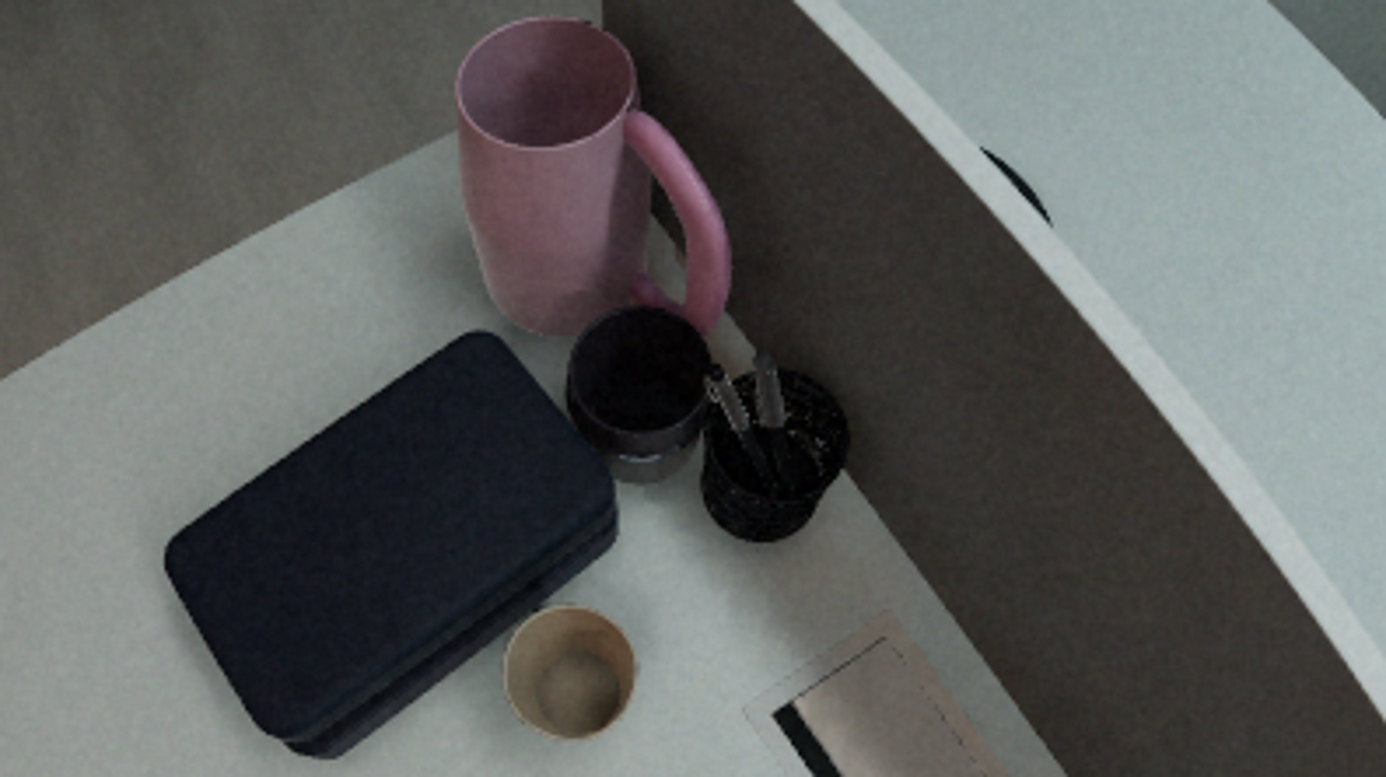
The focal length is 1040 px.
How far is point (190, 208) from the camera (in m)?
1.679
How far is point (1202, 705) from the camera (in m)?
0.411
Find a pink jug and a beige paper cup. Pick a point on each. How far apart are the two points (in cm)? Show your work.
Pink jug: pixel (540, 229), depth ≈ 61.1 cm
Beige paper cup: pixel (589, 663), depth ≈ 63.3 cm
Gap across the image ≈ 27.2 cm
Depth gap = 63.3 − 61.1 = 2.2 cm
Distance = √(gap across the image² + depth gap²) = √(27.2² + 2.2²) = 27.3 cm
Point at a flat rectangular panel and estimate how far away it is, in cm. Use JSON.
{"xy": [876, 740], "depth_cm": 61.9}
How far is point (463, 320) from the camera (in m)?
0.750
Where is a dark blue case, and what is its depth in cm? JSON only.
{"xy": [435, 453], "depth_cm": 61.1}
